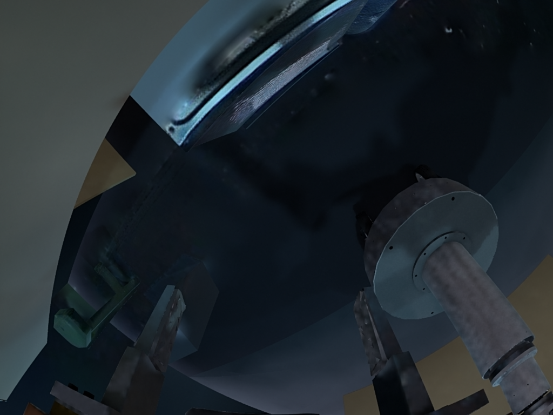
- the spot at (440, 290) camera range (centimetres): 55.3
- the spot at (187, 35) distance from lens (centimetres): 31.8
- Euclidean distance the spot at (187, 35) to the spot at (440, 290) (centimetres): 86.1
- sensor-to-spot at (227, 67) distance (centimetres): 34.0
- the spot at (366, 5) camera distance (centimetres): 43.3
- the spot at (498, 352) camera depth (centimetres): 28.2
